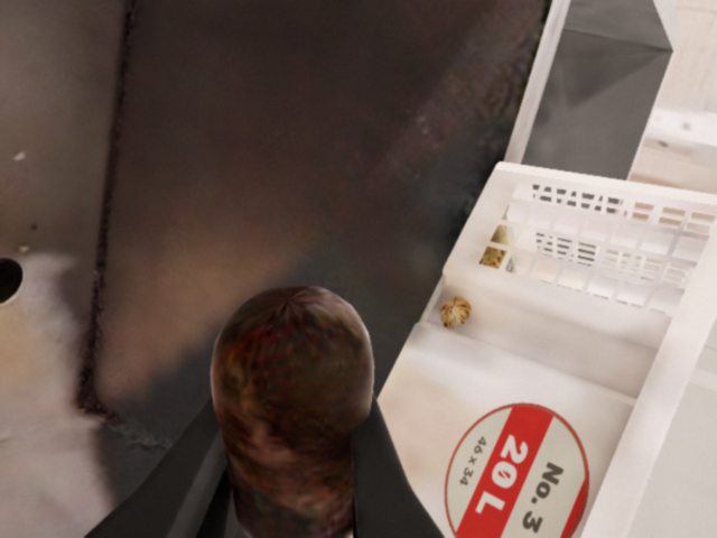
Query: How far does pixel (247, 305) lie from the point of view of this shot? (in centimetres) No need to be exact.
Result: 10
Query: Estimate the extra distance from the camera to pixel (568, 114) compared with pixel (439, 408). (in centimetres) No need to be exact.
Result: 101
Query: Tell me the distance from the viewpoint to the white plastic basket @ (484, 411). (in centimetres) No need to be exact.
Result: 39
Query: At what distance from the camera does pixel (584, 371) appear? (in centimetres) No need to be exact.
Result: 39
